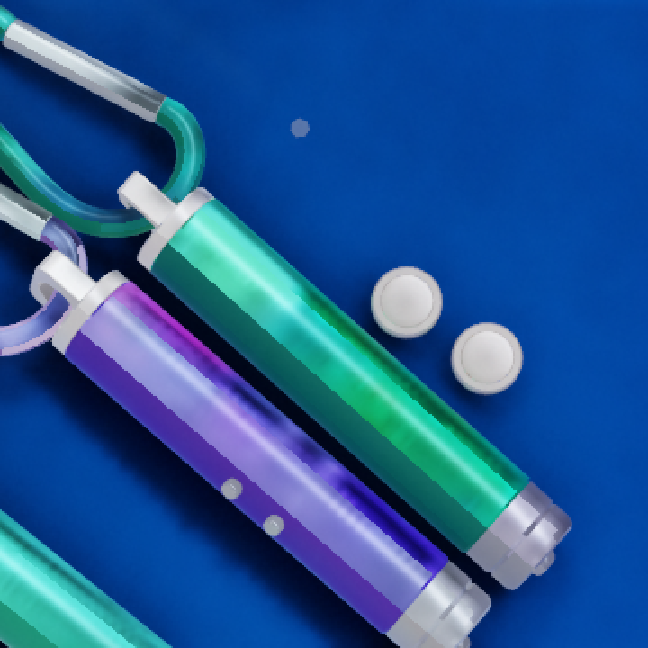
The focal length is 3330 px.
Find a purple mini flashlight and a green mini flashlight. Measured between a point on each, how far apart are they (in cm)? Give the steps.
Purple mini flashlight: pixel (384, 591), depth: about 41.6 cm
Green mini flashlight: pixel (288, 326), depth: about 41.9 cm
Difference across the image: about 3.5 cm
Depth difference = 41.9 - 41.6 = 0.3 cm
Total distance = sqrt(difference across the image^2 + depth difference^2) = sqrt(3.5^2 + 0.3^2) = 3.5 cm
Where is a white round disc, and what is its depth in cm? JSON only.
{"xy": [405, 288], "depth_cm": 42.9}
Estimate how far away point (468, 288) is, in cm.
43.4
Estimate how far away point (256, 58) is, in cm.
43.7
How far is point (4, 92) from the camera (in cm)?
43.6
